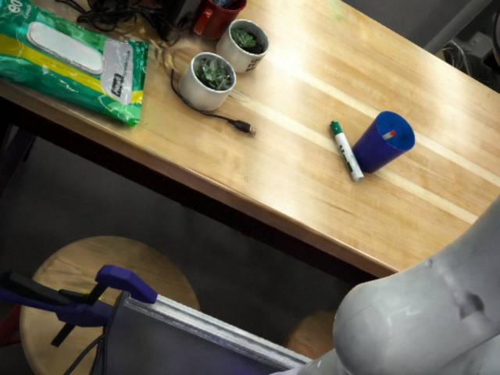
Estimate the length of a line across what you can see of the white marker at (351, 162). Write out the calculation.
Physical size ≈ 9.3 cm
Edge pixels: (338, 133), (359, 180)
Apparent size = √((359 - 338)² + (180 - 133)²) = 51 px
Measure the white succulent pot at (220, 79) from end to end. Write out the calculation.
Physical size ≈ 9.6 cm
Edge pixels: (191, 105), (223, 57)
Apparent size = √((223 - 191)² + (105 - 57)²) = 58 px
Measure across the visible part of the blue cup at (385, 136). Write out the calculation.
Physical size ≈ 11.1 cm
Edge pixels: (354, 157), (408, 122)
Apparent size = √((408 - 354)² + (157 - 122)²) = 64 px
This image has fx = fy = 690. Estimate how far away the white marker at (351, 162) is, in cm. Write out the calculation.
Depth = focal length · physical size / apparent size = 690 · 9.3 / 51 = 125.8 cm
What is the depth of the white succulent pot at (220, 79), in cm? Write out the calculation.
Depth = focal length · physical size / apparent size = 690 · 9.6 / 58 = 114.2 cm
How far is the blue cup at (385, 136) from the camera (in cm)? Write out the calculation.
Depth = focal length · physical size / apparent size = 690 · 11.1 / 64 = 119.7 cm
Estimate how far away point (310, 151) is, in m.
1.216
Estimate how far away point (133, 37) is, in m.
1.156
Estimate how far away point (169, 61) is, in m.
1.167
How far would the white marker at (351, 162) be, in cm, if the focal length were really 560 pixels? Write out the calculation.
Depth = focal length · physical size / apparent size = 560 · 9.3 / 51 = 102.1 cm
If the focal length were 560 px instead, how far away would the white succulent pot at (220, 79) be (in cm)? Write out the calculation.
Depth = focal length · physical size / apparent size = 560 · 9.6 / 58 = 92.7 cm
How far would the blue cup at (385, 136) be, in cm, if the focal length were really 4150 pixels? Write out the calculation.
Depth = focal length · physical size / apparent size = 4150 · 11.1 / 64 = 719.8 cm
